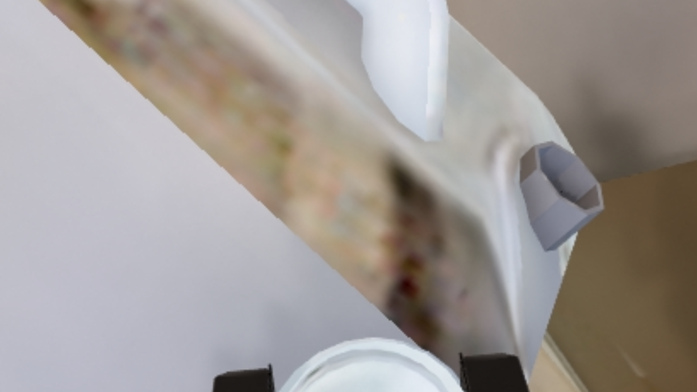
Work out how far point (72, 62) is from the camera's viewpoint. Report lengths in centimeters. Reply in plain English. In this image, the depth of point (72, 62) is roughly 25.7 cm.
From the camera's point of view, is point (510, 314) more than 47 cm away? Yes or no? no
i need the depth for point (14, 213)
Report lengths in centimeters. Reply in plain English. Relative to the camera, point (14, 213) sits at a depth of 28.3 cm.
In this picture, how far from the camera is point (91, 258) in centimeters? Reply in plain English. The distance between the camera and point (91, 258) comes out to 28.0 cm.
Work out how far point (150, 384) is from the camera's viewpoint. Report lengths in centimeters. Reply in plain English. The range from the camera to point (150, 384) is 29.2 cm.
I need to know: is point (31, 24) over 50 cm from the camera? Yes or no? no
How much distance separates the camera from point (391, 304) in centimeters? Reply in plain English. From the lens, point (391, 304) is about 25.9 cm away.
